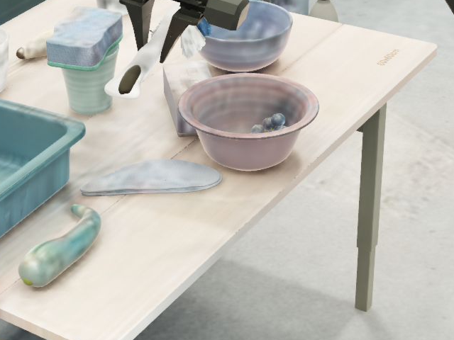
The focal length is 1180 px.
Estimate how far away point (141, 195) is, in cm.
135.5
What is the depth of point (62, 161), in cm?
134.9
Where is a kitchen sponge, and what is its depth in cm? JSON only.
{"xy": [101, 32], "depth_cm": 147.1}
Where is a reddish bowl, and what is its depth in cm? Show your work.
Location: (218, 131)
Edges: (185, 121), (311, 121)
Apparent size = 311 − 185 = 126 px
Actual size ≈ 14.4 cm
Distance from the camera = focal length × actual size ÷ apparent size = 1180 × 14.4 ÷ 126 = 134.9 cm
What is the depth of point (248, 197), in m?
1.34
